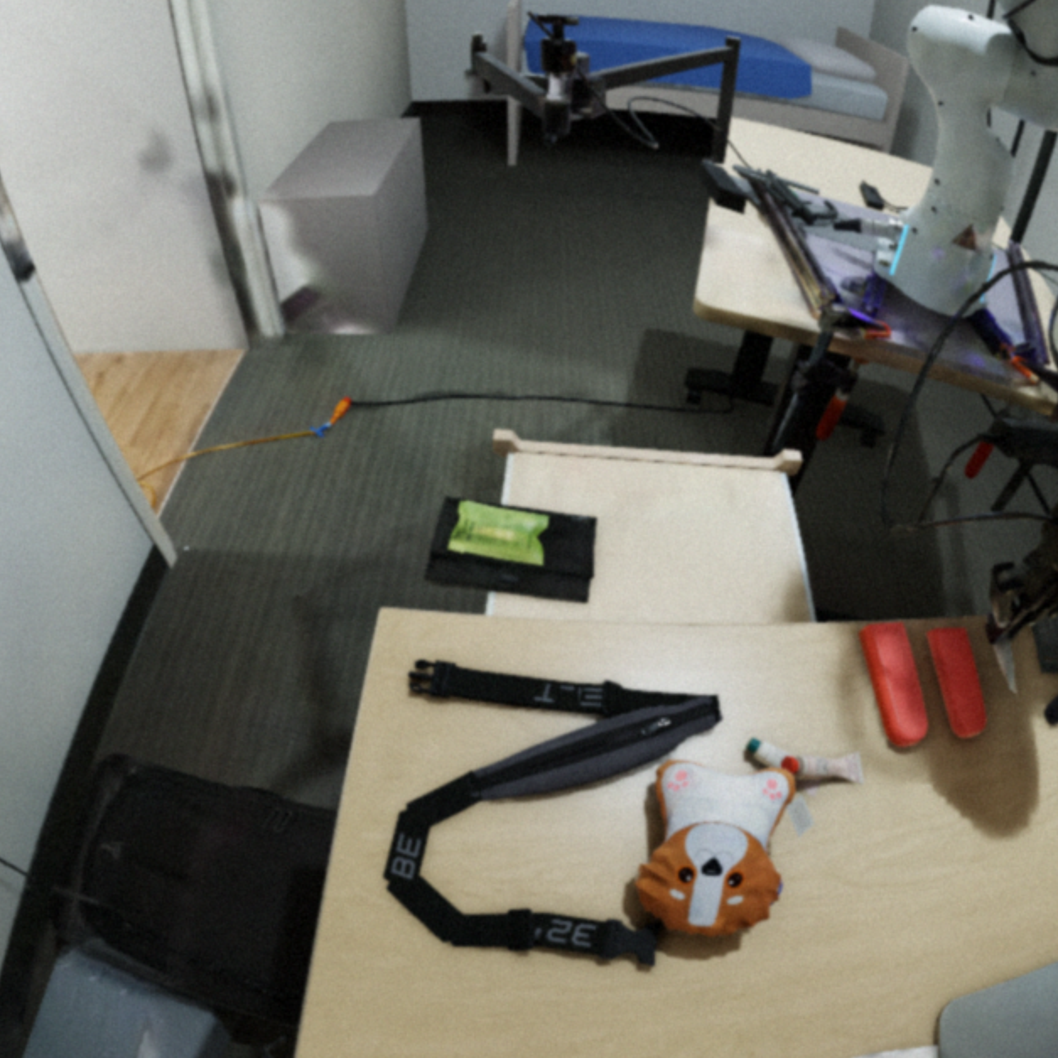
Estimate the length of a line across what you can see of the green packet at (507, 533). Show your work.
Physical span ≈ 8.7 cm
Opposite edges: (455, 525), (538, 538)
Span in the image = √((538 − 455)² + (538 − 525)²) = 84 px
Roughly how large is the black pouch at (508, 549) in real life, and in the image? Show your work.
Physical span ≈ 17.0 cm
Opposite edges: (432, 539), (593, 562)
Span in the image = √((593 − 432)² + (562 − 539)²) = 163 px
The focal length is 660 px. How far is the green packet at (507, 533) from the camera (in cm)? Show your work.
Distance from the camera = focal length × physical span / span in the image = 660 × 8.7 / 84 = 68.4 cm
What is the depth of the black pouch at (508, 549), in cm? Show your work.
Distance from the camera = focal length × physical span / span in the image = 660 × 17.0 / 163 = 68.8 cm
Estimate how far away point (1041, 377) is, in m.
0.651
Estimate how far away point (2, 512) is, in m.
0.925
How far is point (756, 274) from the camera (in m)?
0.847
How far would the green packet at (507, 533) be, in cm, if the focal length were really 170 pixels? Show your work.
Distance from the camera = focal length × physical span / span in the image = 170 × 8.7 / 84 = 17.6 cm
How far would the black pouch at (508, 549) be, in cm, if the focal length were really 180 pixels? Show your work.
Distance from the camera = focal length × physical span / span in the image = 180 × 17.0 / 163 = 18.8 cm
